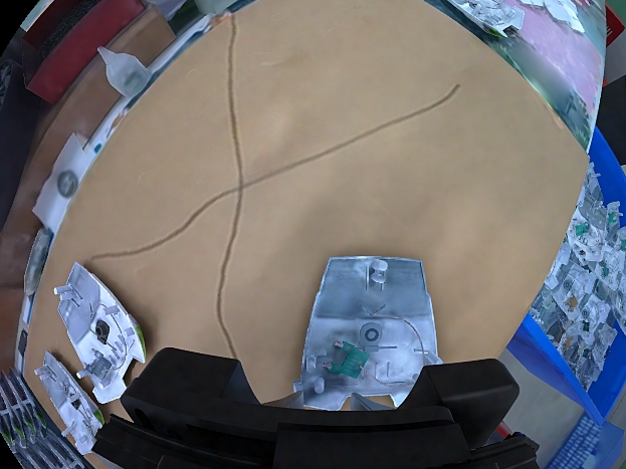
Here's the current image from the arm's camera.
Prompt: How far back from the lens is the point at (272, 81)? In cm, please. Round it. Spell it out.
Response: Nineteen centimetres.

Prompt: Determine the distance from the point at (594, 207) to the plastic shell located at (90, 413). In cm, please. Round it. Spell it out.
Response: Seventy-seven centimetres.

Prompt: In the actual world, the point at (384, 368) is how far from the point at (272, 81)? In cm, please. Round it. Spell it out.
Response: Twenty-four centimetres.

Prompt: how far away is the point at (107, 237) from the camera in this shot
In cm, please. Round it. Spell it out.
Response: Nineteen centimetres.

Prompt: distance camera the plastic shell located at (90, 413)
In cm, please. Round it. Spell it out.
Response: Fifteen centimetres.

Prompt: Checking: how far is the point at (73, 219) from my camera right now? In cm, please. Round it. Spell it out.
Response: Nineteen centimetres.

